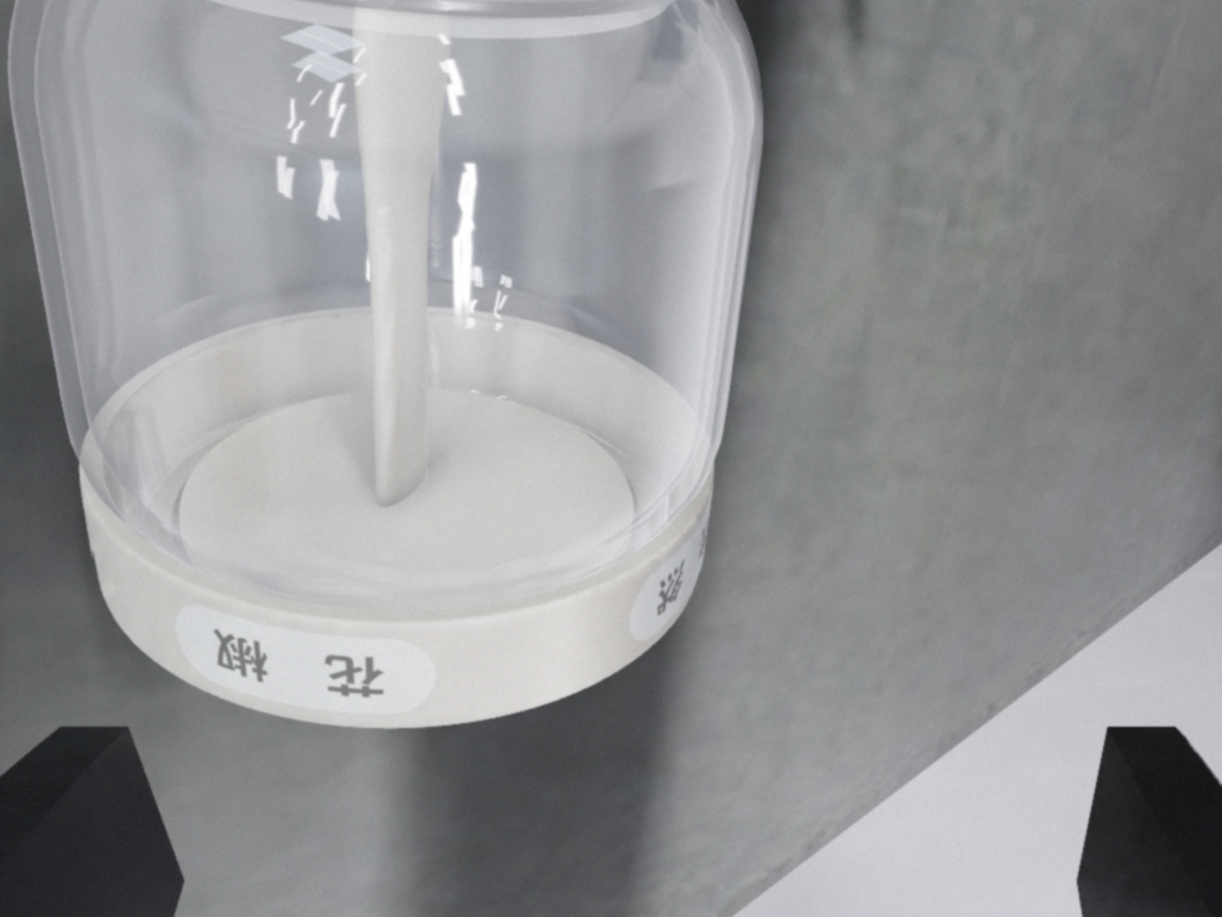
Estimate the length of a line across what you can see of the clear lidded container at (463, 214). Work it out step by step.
Physical span ≈ 7.1 cm
Opposite edges: (47, 324), (738, 324)
Span in pixels = 738 − 47 = 691 px
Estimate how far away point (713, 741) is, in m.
0.36
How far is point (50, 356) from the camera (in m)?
0.17
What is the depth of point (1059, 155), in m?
0.36
